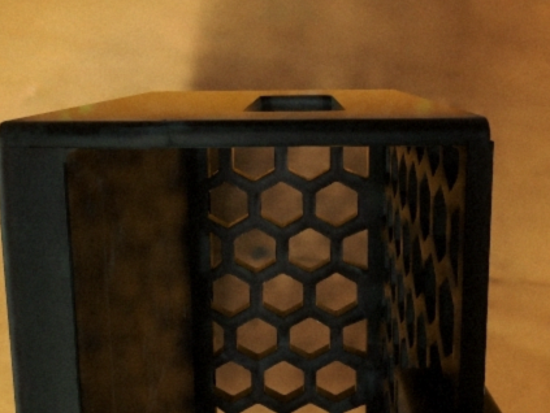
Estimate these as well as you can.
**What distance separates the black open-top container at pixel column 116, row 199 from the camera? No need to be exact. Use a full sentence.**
The black open-top container at pixel column 116, row 199 is at a depth of 16 cm.

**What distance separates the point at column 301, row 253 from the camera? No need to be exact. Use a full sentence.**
The point at column 301, row 253 is at a depth of 31 cm.

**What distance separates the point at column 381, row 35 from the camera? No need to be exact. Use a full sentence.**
The point at column 381, row 35 is at a depth of 29 cm.

